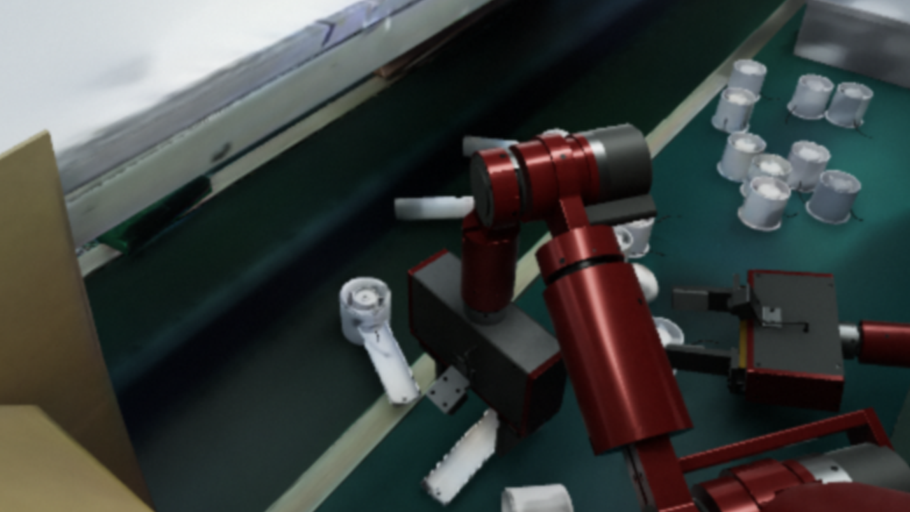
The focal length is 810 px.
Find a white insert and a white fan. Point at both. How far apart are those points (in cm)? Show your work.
White insert: pixel (847, 99), depth ~ 125.9 cm
White fan: pixel (397, 374), depth ~ 87.0 cm
Difference in the image plane ~ 77.9 cm
Depth difference = 125.9 - 87.0 = 38.9 cm
Straight-line distance = sqrt(difference in the image plane**2 + depth difference**2) = sqrt(77.9**2 + 38.9**2) = 87.1 cm
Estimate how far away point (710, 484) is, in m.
0.486
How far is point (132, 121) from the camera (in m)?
0.453
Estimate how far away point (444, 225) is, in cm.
109.3
